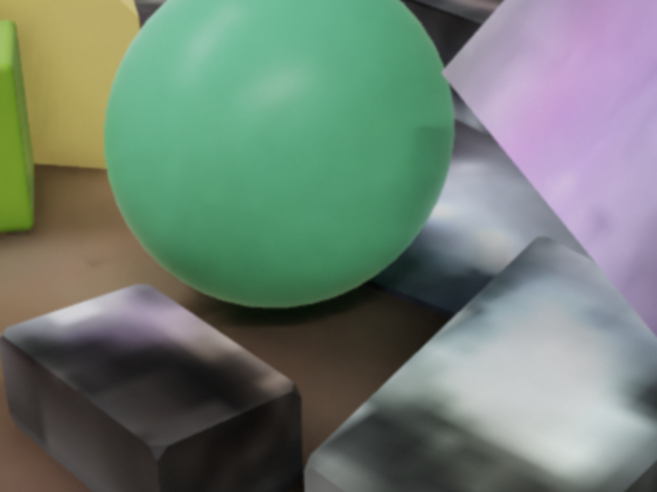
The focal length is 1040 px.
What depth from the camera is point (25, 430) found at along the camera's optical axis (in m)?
0.194

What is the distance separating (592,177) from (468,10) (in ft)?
0.772

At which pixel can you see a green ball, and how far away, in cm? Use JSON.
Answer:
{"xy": [250, 162], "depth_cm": 19.4}

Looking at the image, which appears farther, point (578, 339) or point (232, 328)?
point (232, 328)

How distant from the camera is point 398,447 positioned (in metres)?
0.171

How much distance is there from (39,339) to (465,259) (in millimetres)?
113

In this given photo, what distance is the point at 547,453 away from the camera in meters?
0.170

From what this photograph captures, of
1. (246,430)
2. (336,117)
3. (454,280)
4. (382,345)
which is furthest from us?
(454,280)

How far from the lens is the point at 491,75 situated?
168 mm

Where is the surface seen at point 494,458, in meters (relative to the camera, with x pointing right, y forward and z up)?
(0.027, 0.169, -0.034)

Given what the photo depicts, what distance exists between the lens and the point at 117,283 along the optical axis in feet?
0.824

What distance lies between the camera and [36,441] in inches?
7.55

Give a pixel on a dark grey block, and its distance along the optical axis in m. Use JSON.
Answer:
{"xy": [184, 390], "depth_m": 0.172}

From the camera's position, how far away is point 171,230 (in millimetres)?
205

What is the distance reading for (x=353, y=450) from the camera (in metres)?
0.171

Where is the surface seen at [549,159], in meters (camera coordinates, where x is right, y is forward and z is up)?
(0.029, 0.138, 0.011)

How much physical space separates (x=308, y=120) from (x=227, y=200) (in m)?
0.022

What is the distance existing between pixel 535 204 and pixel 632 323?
8.9 centimetres

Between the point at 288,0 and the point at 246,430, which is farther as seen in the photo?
the point at 288,0
